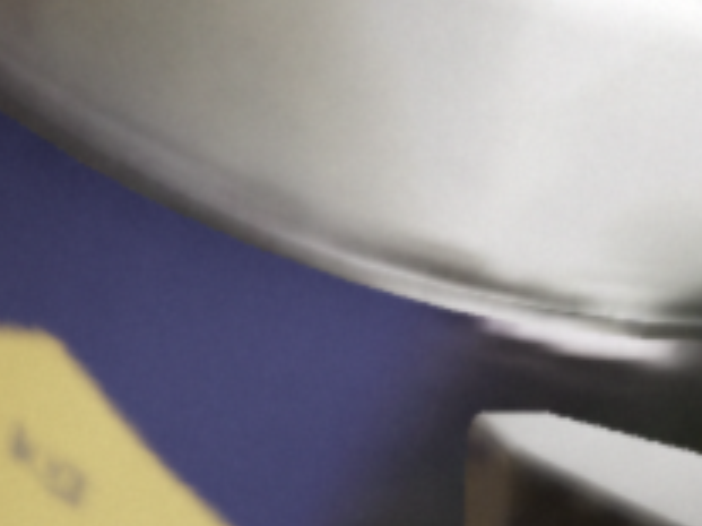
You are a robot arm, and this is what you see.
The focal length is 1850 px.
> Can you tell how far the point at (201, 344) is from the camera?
8.0 inches
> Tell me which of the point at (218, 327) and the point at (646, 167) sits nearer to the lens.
the point at (646, 167)
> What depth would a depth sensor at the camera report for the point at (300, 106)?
6.8 inches
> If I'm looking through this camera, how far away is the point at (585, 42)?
6.4 inches
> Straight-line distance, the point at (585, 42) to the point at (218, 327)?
2.3 inches
